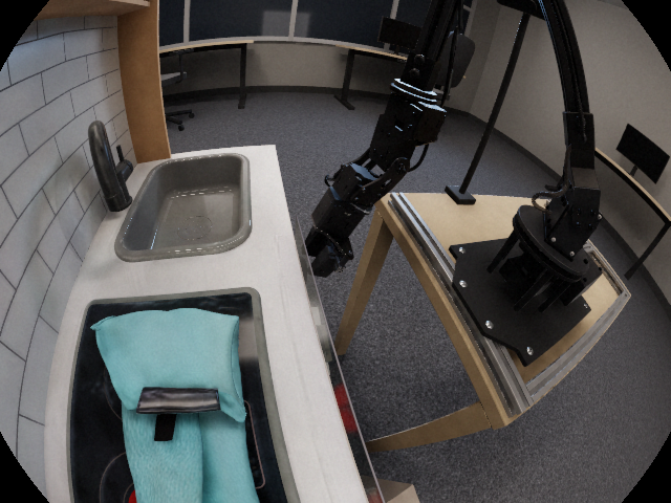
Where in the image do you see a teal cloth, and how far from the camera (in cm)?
(196, 409), 12.9 cm

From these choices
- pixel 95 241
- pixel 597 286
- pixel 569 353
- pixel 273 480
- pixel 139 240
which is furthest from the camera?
pixel 597 286

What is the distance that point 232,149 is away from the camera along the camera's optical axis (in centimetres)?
43.9

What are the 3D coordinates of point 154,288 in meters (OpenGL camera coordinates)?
(-0.180, -0.037, -0.216)

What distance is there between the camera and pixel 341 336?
2.133 feet

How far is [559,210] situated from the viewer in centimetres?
16.1

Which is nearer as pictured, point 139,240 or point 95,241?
point 95,241

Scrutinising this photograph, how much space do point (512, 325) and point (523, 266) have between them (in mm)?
59

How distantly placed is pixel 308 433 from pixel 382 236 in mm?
303

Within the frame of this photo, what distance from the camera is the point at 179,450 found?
114mm

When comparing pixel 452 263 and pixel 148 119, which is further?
pixel 148 119

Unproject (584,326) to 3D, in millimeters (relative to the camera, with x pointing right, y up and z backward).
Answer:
(363, -109, -248)

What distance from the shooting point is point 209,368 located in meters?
0.157

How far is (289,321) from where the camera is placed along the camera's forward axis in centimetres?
22.0

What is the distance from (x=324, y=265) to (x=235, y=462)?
23.0 centimetres

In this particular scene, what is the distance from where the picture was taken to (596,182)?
12.0cm

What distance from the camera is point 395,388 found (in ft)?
2.231

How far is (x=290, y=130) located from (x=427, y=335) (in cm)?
180.4
